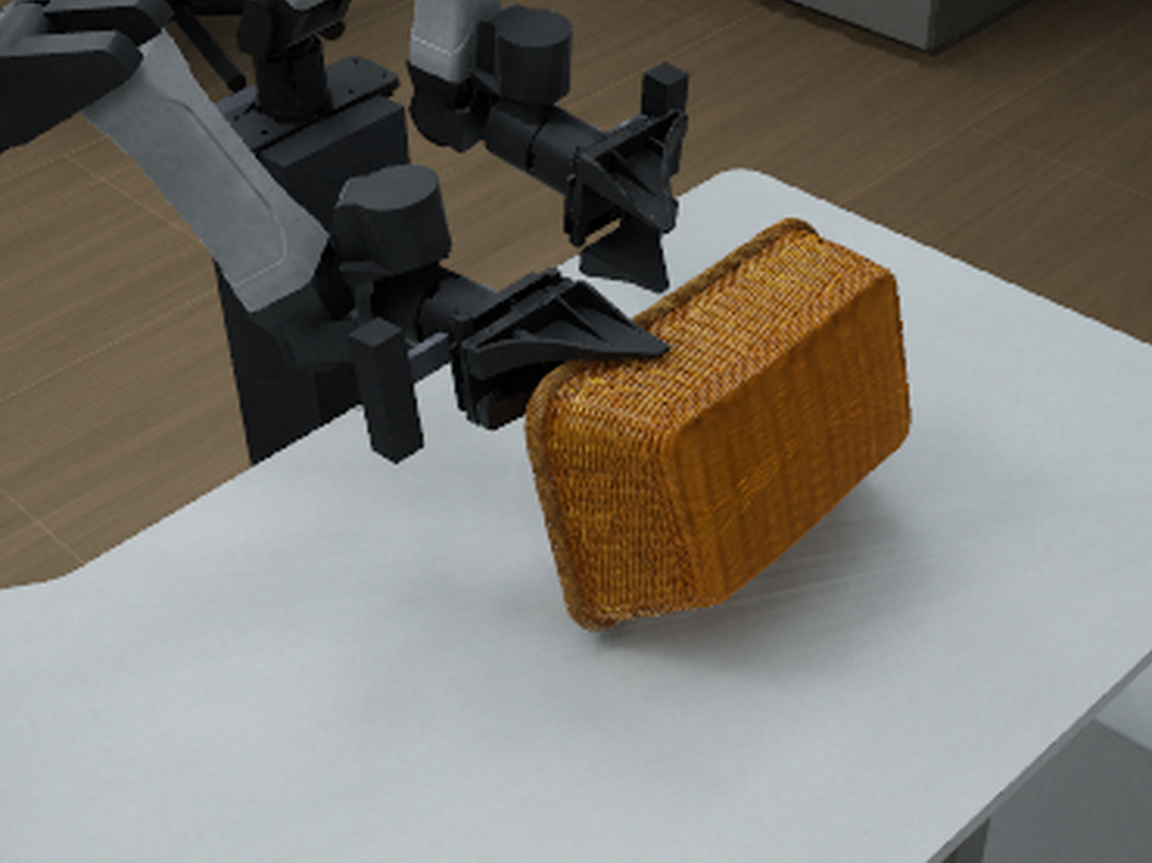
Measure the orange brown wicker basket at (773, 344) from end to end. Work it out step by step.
True span ≈ 27.9 cm
Opposite edges: (551, 543), (899, 311)
Apparent span = √((899 − 551)² + (543 − 311)²) = 418 px
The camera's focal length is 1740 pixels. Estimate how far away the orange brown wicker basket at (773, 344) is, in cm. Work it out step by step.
Distance = focal length × true span / apparent span = 1740 × 27.9 / 418 = 116.1 cm
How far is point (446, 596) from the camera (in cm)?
121.4
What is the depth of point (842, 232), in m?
1.537
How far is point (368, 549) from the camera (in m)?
1.257
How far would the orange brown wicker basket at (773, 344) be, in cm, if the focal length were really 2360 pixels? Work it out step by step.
Distance = focal length × true span / apparent span = 2360 × 27.9 / 418 = 157.5 cm
